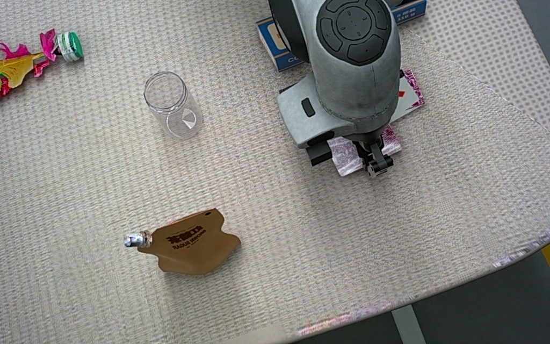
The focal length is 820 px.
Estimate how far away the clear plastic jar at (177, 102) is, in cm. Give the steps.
Physical span ≈ 5.4 cm
Edge pixels: (155, 117), (191, 93)
Span in pixels = √((191 − 155)² + (117 − 93)²) = 43 px
Distance = focal length × physical span ÷ span in pixels = 820 × 5.4 ÷ 43 = 103.0 cm
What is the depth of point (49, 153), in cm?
112.8
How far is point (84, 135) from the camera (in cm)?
113.0
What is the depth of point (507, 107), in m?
1.07
